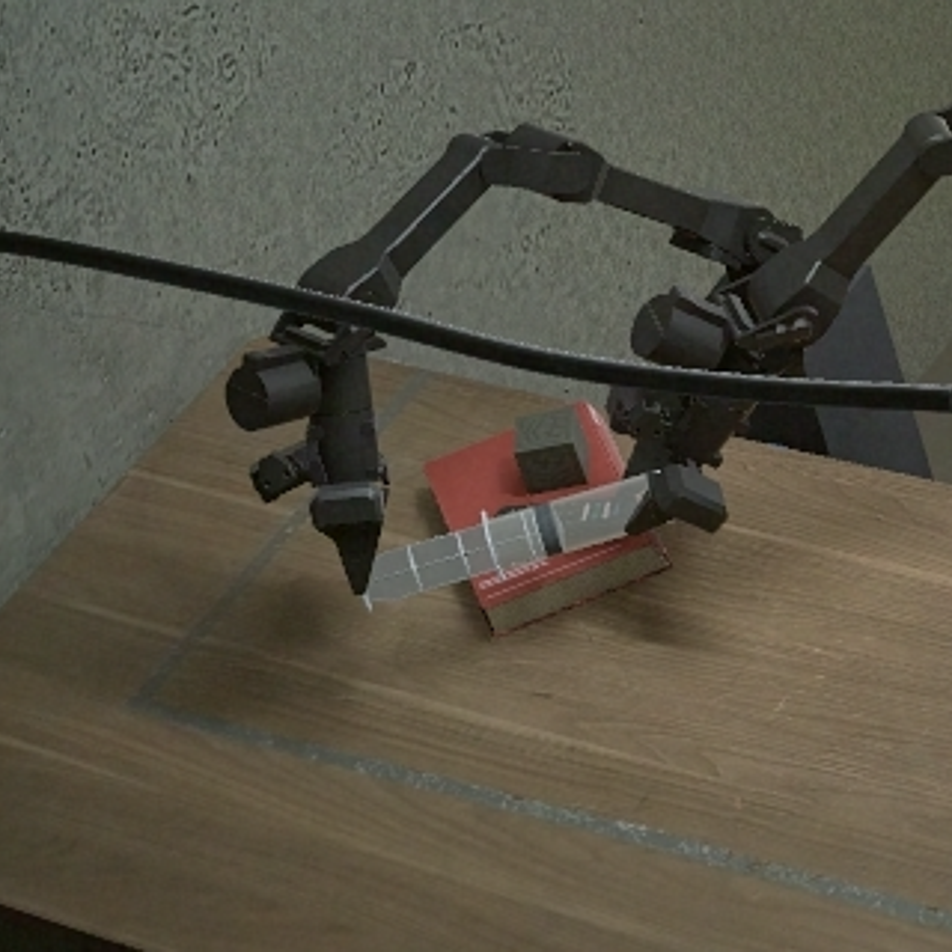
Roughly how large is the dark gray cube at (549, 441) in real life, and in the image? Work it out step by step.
True size ≈ 7.4 cm
Endpoints: (543, 411), (559, 490)
Apparent size = √((559 - 543)² + (490 - 411)²) = 81 px
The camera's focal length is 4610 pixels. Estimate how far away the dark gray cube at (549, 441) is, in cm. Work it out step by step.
Distance = focal length · true size / apparent size = 4610 · 7.4 / 81 = 421.2 cm
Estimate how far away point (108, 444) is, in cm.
441.8
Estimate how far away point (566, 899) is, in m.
3.820
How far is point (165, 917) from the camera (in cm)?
393.1
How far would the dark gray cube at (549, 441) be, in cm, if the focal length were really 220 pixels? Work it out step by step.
Distance = focal length · true size / apparent size = 220 · 7.4 / 81 = 20.1 cm
